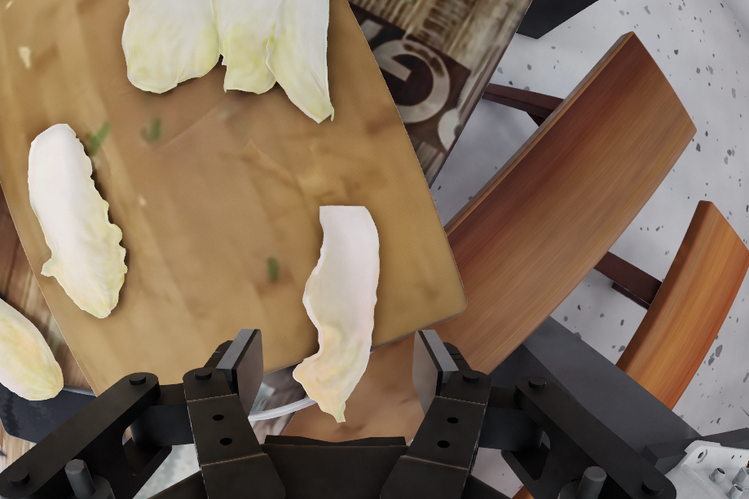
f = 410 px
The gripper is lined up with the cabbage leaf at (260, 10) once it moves 40 millimetres left and 154 millimetres up.
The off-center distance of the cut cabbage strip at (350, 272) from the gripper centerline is 6 millimetres right.
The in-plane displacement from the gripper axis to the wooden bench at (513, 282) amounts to 239 millimetres right and 69 millimetres down.
